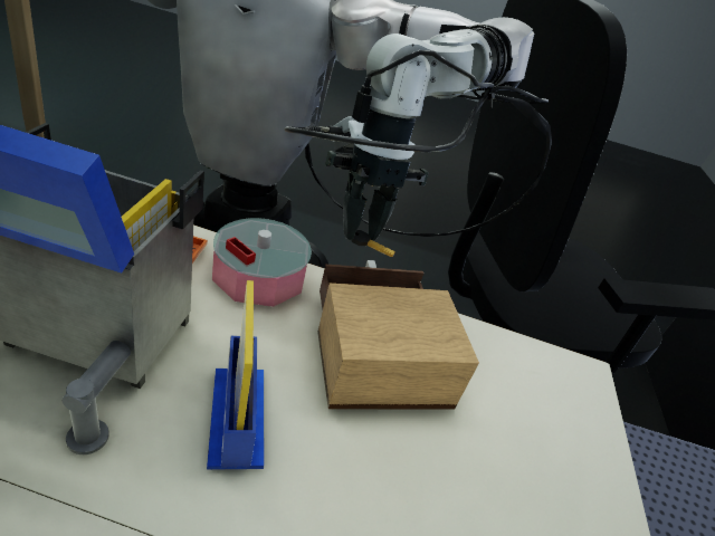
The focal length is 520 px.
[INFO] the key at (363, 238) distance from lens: 57.3 cm
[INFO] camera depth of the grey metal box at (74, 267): 42.3 cm
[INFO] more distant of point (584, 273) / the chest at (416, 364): point (584, 273)
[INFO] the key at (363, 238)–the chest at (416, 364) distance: 14.9 cm
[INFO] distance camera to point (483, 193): 113.2 cm
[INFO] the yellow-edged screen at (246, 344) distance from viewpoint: 40.3 cm
